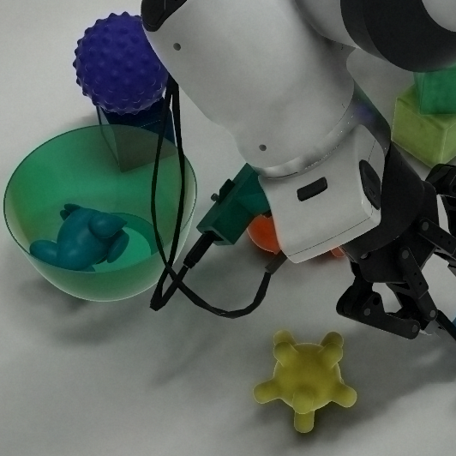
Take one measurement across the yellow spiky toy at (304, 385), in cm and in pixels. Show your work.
Real size ≈ 6.6 cm
Edges: (303, 432), (306, 342)
Size in the image = √((306 - 303)² + (432 - 342)²) = 90 px
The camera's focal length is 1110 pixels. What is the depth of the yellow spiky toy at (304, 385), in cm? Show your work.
Depth = focal length × real size / size in the image = 1110 × 6.6 / 90 = 81.4 cm
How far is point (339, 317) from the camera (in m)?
0.884
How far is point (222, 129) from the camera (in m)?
1.023
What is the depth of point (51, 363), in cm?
86.5
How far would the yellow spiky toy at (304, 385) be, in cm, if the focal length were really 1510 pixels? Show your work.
Depth = focal length × real size / size in the image = 1510 × 6.6 / 90 = 110.7 cm
